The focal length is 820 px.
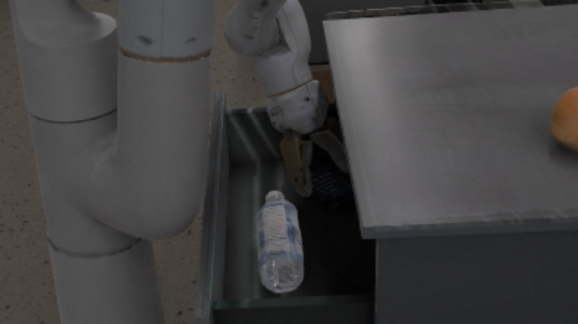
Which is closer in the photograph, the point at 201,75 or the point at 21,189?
the point at 201,75

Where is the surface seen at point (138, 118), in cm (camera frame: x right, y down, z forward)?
(-18.1, -5.3, 98.1)

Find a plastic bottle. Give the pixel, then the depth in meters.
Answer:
(283, 249), 1.108 meters

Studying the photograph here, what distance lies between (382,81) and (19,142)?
2049mm

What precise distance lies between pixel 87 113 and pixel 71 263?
0.247 metres

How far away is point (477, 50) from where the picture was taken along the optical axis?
1.240 m

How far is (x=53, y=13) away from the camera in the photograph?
40.56 inches

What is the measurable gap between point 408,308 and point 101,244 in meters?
0.472

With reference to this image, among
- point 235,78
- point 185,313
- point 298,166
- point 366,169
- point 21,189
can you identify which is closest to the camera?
point 366,169

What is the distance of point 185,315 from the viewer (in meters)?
2.052

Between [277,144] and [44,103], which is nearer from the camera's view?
[44,103]

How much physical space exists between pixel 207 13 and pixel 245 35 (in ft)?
0.890

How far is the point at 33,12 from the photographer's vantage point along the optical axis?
1021 millimetres

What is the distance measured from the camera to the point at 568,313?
3.053ft

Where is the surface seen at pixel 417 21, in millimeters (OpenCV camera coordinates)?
(206, -227, 1353)

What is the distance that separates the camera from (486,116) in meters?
1.059

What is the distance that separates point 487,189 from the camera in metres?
0.911

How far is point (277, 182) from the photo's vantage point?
138.2cm
